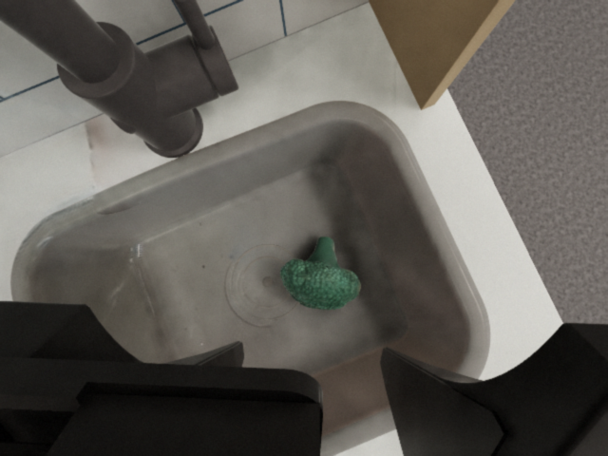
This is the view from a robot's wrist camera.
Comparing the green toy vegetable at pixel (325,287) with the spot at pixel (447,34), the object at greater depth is the green toy vegetable at pixel (325,287).
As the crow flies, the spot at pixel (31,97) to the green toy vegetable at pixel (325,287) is 18.8 centimeters.
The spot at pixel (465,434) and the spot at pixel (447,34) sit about 14.8 centimeters from each other.
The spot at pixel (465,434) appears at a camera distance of 7.6 centimeters.
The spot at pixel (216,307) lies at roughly 23.7 centimeters from the camera.
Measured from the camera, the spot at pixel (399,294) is 22.8 centimeters away.
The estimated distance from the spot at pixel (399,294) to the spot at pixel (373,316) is 2.5 centimeters.
